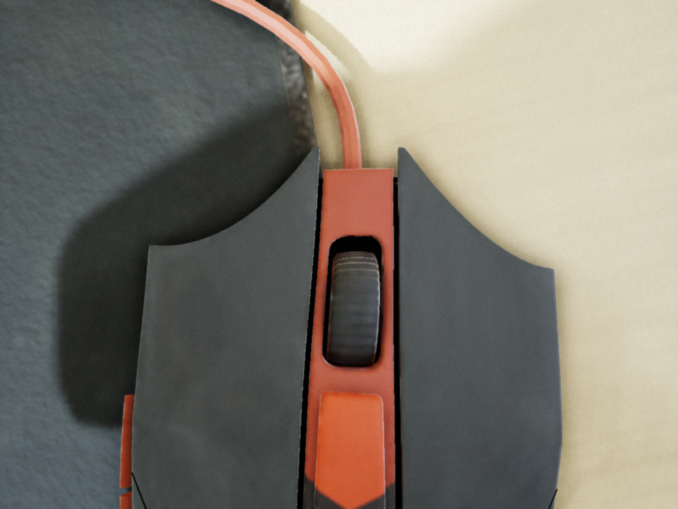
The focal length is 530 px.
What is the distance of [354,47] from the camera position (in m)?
0.10

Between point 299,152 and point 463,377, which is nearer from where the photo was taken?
point 463,377

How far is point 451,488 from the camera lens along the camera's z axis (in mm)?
70

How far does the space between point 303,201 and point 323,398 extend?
0.03 meters

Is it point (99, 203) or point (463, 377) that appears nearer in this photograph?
point (463, 377)

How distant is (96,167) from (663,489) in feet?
0.42

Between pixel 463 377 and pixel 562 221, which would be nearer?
pixel 463 377

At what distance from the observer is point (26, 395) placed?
0.10 meters

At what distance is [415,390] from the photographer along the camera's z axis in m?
0.07

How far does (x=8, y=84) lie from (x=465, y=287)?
0.09 m

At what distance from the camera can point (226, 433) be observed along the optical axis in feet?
0.23

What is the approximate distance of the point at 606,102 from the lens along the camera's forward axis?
4.05 inches

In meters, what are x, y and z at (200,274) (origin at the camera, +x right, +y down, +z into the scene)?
(-0.021, 0.003, 0.081)

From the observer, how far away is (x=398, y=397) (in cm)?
7.7

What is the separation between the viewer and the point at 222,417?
7.2cm

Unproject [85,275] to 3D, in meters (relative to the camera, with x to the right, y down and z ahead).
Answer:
(-0.049, 0.004, 0.101)

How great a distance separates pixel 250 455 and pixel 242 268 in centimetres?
2.7
